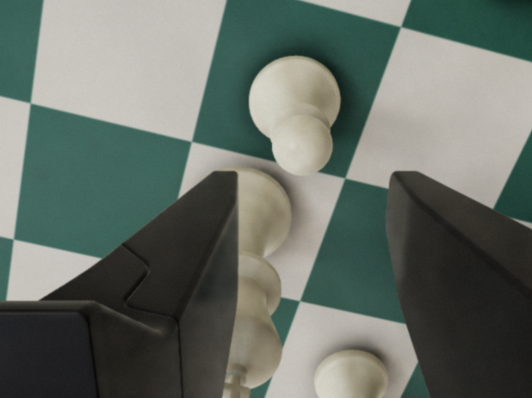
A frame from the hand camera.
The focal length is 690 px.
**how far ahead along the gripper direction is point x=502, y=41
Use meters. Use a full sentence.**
The approach depth from the fingertips to point x=502, y=41 is about 0.052 m.

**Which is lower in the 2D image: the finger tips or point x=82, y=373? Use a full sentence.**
In the 2D image, point x=82, y=373 appears lower than the finger tips.

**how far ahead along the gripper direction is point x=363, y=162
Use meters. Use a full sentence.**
The approach depth from the fingertips to point x=363, y=162 is about 0.051 m.

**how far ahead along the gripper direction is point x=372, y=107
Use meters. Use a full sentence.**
The approach depth from the fingertips to point x=372, y=107 is about 0.052 m.

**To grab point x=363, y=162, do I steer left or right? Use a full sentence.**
Point x=363, y=162 is positioned to the gripper's right.

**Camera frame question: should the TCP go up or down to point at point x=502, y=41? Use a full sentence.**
In this camera frame, the fingers aim at point x=502, y=41 once they move up.

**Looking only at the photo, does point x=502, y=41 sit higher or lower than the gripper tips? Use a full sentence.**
In the photo, point x=502, y=41 appears higher than the gripper tips.

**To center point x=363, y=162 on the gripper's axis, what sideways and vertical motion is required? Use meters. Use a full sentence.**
To line the gripper up with point x=363, y=162 in its own frame, it should move 0.018 m right and 0.017 m down.

